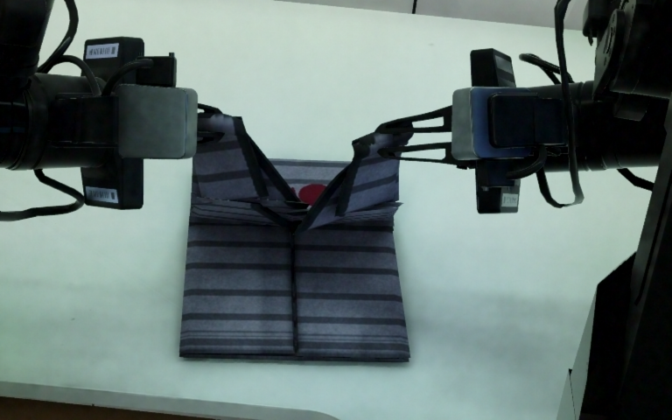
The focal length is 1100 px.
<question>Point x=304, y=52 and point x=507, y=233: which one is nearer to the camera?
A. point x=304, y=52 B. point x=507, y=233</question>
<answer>B.</answer>
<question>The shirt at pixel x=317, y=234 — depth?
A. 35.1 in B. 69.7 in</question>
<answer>A.</answer>
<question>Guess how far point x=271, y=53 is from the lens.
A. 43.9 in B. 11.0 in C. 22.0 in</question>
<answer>A.</answer>
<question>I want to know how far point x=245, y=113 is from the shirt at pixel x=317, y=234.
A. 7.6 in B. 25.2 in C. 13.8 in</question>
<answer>A.</answer>
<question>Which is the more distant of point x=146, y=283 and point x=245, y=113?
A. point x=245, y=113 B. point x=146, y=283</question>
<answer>A.</answer>
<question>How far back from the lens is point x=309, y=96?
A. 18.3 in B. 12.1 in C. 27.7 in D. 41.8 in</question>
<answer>D.</answer>
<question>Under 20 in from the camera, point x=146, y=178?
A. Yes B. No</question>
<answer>B.</answer>
